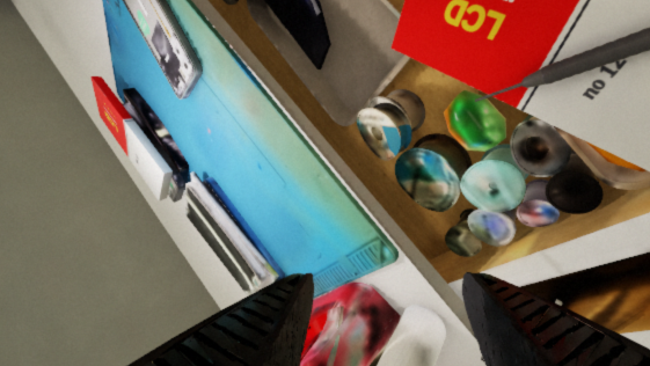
**Question:** Need depth of the open silver smartphone @ column 180, row 73 from the camera. Tell me briefly.
**Answer:** Depth: 0.302m.

**Question:** I'd like to know the distance between the white bottle @ column 409, row 363 and the spot at pixel column 394, row 28. Tell me briefly.
**Answer:** It comes to 0.259m.

**Question:** At what distance from the camera does the white bottle @ column 409, row 363 appear? Tell me briefly.
**Answer:** It's about 0.184m away.

**Question:** Compared to the spot at pixel column 531, row 300, how much farther from the lens is the spot at pixel column 345, row 33? Tell me briefly.
**Answer:** About 0.196m further away.

**Question:** What's the depth to the small round container @ column 547, row 148? Tell me briefly.
**Answer:** The small round container @ column 547, row 148 sits about 0.148m away.

**Question:** Between the spot at pixel column 394, row 28 and the spot at pixel column 638, row 6, which is at greater depth? Tell me briefly.
**Answer:** The spot at pixel column 394, row 28 is the farther one.

**Question:** Roughly how far is the open silver smartphone @ column 180, row 73 from the spot at pixel column 626, row 90 in the actual scene? Tell me briefly.
**Answer:** Roughly 0.358m.

